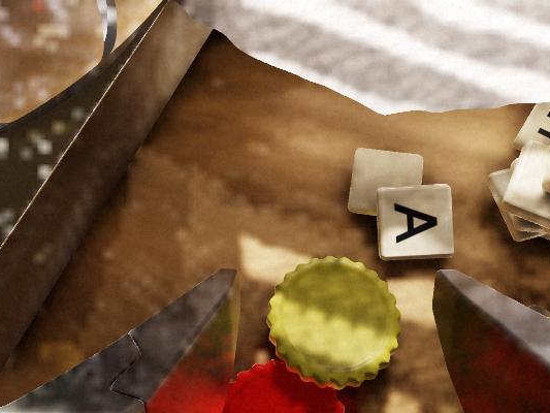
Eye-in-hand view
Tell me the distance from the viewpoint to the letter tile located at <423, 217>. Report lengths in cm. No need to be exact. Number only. 12
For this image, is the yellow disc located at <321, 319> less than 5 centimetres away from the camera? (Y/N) N
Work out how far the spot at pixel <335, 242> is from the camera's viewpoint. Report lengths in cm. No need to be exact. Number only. 13
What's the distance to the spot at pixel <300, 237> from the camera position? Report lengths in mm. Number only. 131
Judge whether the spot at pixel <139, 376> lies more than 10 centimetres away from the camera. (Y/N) N
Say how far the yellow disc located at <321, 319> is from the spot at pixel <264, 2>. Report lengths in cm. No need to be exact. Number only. 8
